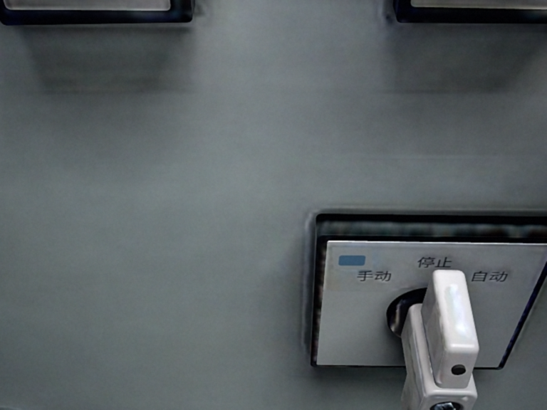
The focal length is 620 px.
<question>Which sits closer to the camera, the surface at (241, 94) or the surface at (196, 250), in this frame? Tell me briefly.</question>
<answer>The surface at (241, 94), by the look of it.</answer>
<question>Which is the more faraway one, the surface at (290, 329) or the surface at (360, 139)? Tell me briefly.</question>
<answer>The surface at (290, 329).</answer>
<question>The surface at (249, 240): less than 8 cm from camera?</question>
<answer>No</answer>
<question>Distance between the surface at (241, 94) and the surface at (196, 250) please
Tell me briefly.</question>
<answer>About 4.2 cm apart.</answer>
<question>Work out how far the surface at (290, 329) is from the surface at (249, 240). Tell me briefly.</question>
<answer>Estimated: 3.4 cm.</answer>
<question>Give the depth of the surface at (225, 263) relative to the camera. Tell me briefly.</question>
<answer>13.8 cm from the camera.</answer>
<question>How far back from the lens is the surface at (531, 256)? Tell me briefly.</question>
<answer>I'd say 12.5 cm.</answer>
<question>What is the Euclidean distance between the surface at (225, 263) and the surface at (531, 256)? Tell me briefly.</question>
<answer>Just about 6.4 cm.</answer>
